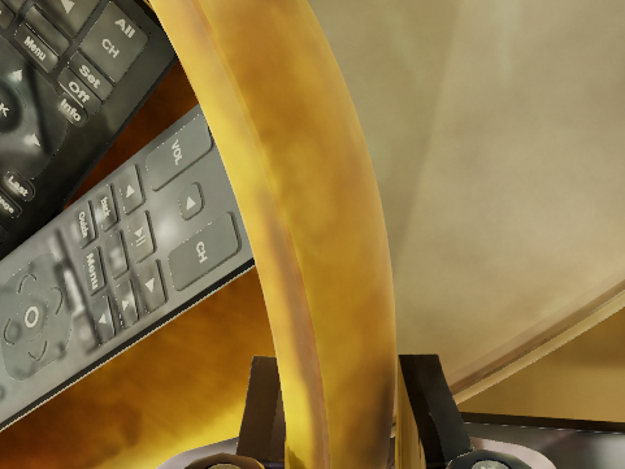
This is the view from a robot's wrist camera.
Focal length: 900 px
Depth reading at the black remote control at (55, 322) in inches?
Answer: Approximately 9 inches.
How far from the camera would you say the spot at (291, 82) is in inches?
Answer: Approximately 5 inches.
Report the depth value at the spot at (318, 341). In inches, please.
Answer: Approximately 5 inches.
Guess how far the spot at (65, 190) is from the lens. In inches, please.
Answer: Approximately 10 inches.
